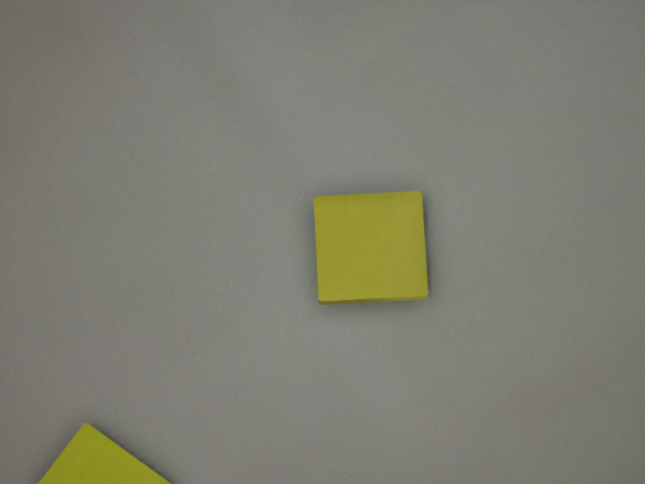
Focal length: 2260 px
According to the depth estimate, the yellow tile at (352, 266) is 52.4cm from the camera.
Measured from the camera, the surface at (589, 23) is 54.3cm away.
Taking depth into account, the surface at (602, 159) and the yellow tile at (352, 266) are 6.5cm apart.
